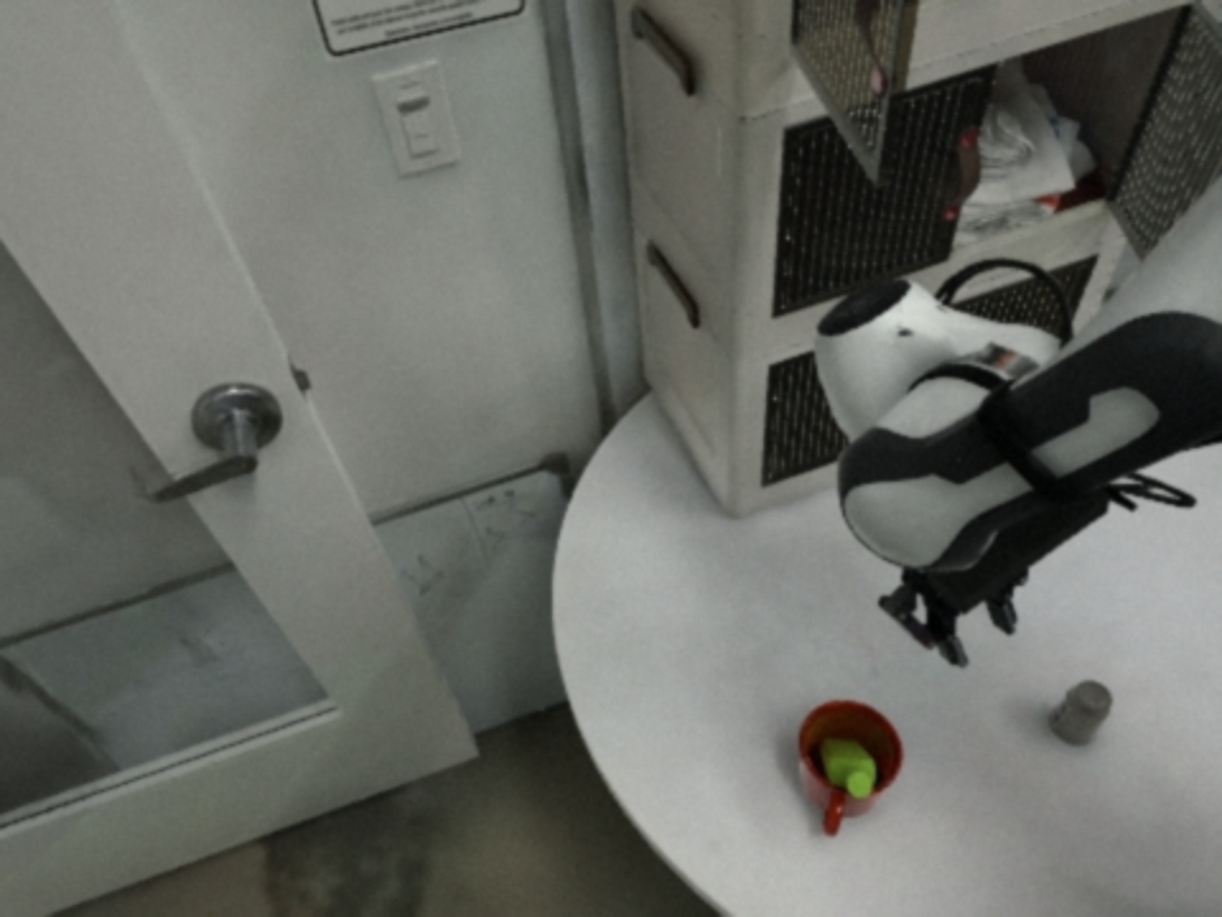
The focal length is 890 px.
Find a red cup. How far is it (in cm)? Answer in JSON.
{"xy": [869, 737], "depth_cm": 87.3}
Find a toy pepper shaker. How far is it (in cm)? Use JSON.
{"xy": [1078, 729], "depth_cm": 85.7}
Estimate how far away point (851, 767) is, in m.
0.80
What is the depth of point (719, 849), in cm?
85.8
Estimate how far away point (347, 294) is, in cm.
108.0
